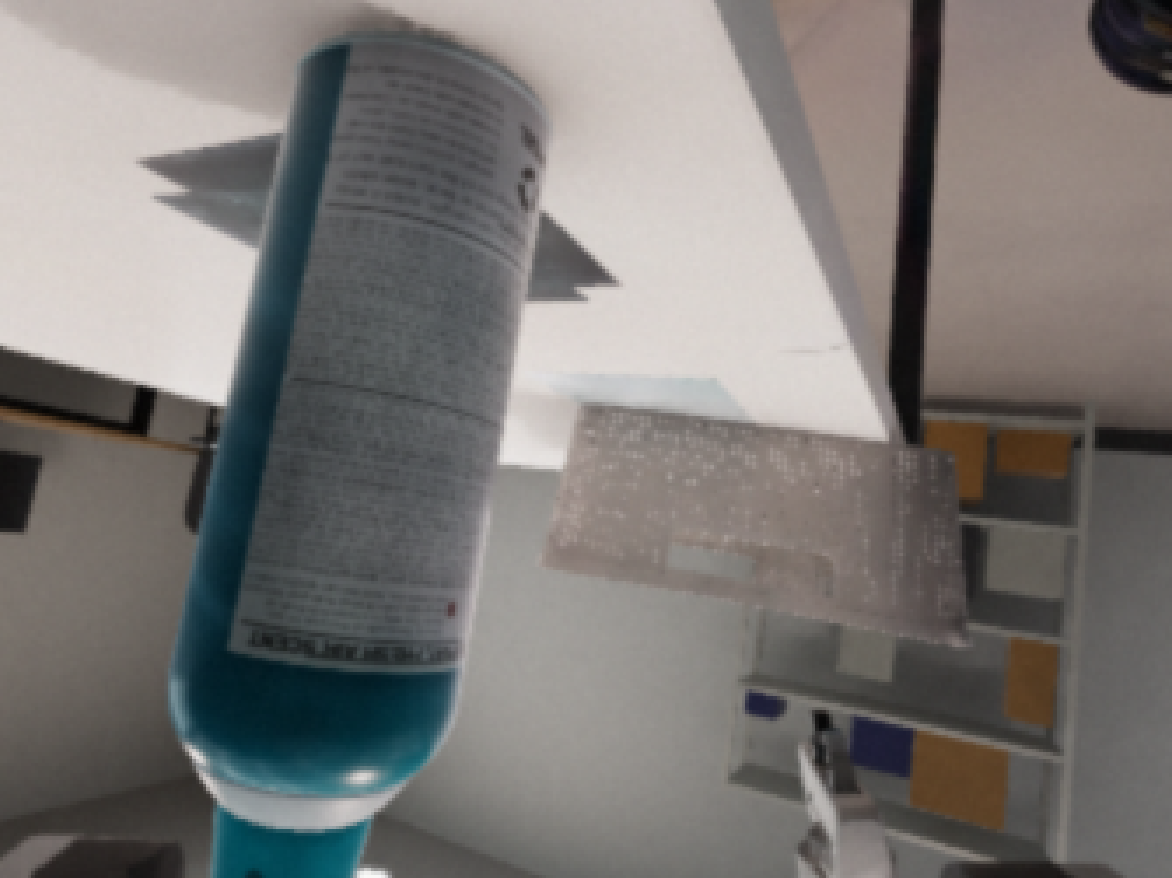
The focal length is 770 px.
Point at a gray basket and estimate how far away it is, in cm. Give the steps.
Position in the image: (876, 484)
Edge pixels: (563, 475), (961, 550)
Apparent size = √((961 − 563)² + (550 − 475)²) = 405 px
True size ≈ 28.7 cm
Distance = focal length × true size ÷ apparent size = 770 × 28.7 ÷ 405 = 54.6 cm
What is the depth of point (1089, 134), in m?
1.383
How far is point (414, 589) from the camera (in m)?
0.158
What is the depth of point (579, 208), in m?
0.242
